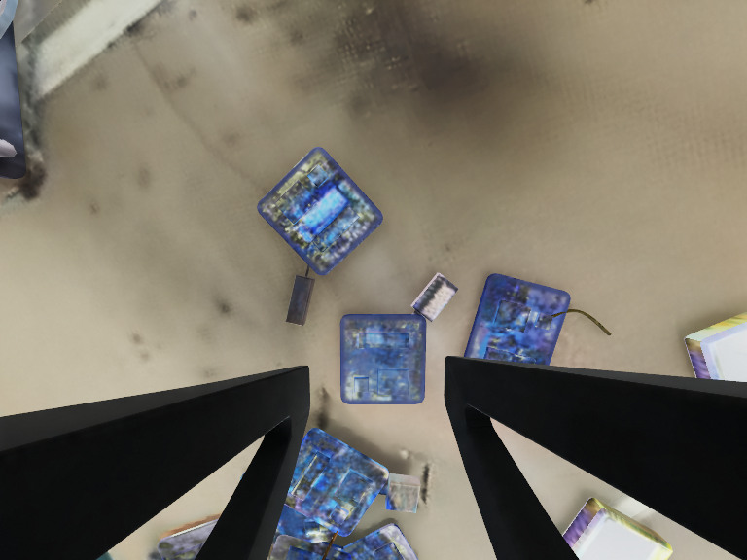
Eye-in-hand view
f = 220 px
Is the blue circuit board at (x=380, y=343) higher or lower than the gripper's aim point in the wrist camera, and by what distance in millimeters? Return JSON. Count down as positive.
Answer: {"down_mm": -8}
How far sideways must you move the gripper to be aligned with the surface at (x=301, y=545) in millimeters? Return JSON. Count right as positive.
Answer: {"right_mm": -28}
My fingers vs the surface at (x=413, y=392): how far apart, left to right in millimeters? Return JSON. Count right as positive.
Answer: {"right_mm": 13}
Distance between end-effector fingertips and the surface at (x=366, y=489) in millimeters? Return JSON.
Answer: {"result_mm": 42}
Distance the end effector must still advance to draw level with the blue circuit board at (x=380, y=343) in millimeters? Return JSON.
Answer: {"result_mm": 10}
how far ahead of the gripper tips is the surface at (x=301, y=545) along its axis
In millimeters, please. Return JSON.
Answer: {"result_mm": 11}
